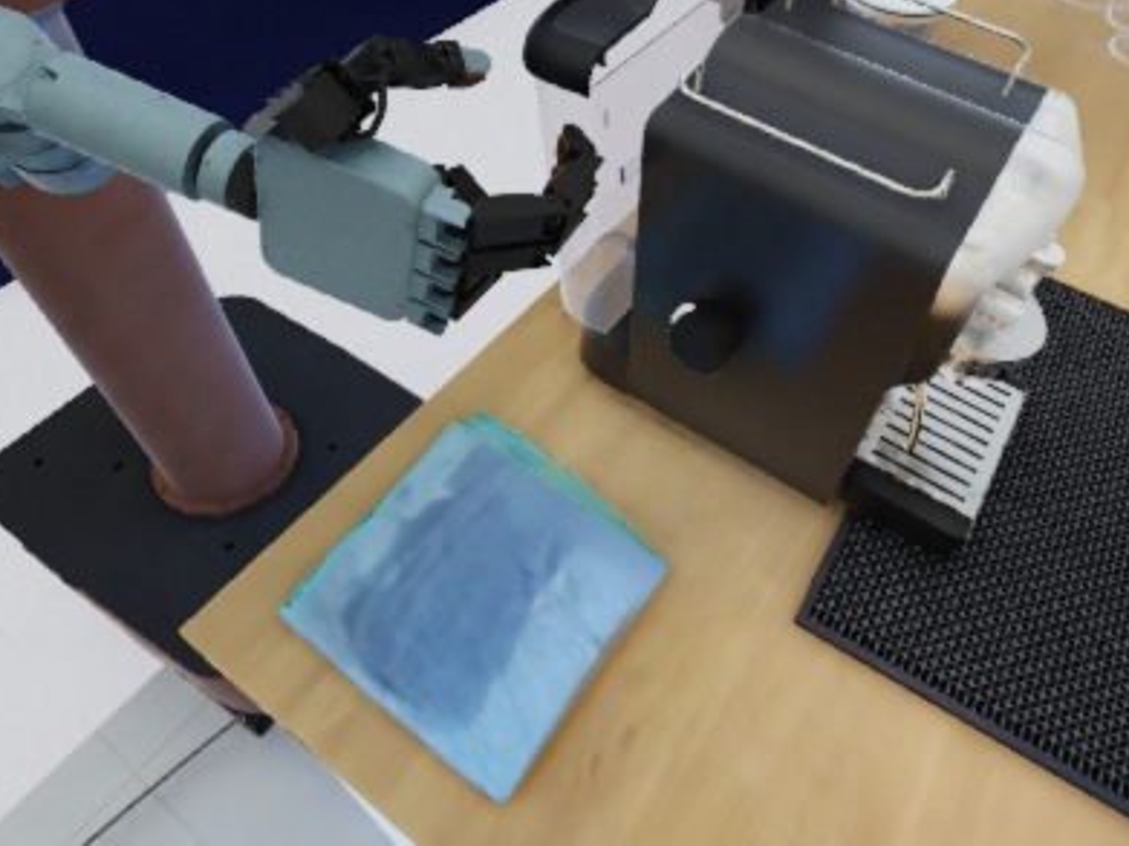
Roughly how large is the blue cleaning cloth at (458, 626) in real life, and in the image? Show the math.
Real size ≈ 19.6 cm
Edges: (386, 711), (583, 482)
Apparent size = sqrt((583 - 386)^2 + (711 - 482)^2) = 302 px
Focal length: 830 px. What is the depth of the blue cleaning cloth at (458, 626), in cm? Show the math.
Depth = focal length * real size / apparent size = 830 * 19.6 / 302 = 53.9 cm
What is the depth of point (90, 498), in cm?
114.7
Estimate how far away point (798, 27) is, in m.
0.534
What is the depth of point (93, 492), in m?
1.152
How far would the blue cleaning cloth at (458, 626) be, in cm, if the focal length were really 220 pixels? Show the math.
Depth = focal length * real size / apparent size = 220 * 19.6 / 302 = 14.3 cm
